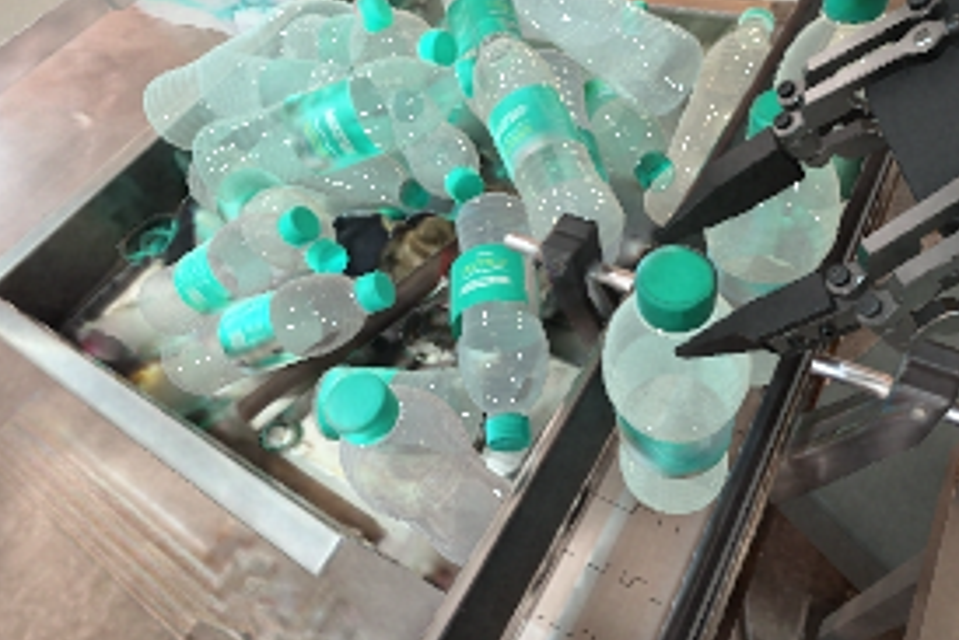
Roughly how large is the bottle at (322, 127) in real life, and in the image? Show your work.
True size ≈ 24.3 cm
Edges: (196, 169), (458, 82)
Size in pixels = sqrt((458 - 196)^2 + (169 - 82)^2) = 276 px
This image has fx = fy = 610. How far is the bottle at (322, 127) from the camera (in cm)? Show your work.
Distance from the camera = focal length * true size / size in pixels = 610 * 24.3 / 276 = 53.7 cm
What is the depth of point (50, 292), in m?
0.631
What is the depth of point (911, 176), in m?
0.171
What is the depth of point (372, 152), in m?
0.532
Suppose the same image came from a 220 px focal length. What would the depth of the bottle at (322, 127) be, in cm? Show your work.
Distance from the camera = focal length * true size / size in pixels = 220 * 24.3 / 276 = 19.4 cm
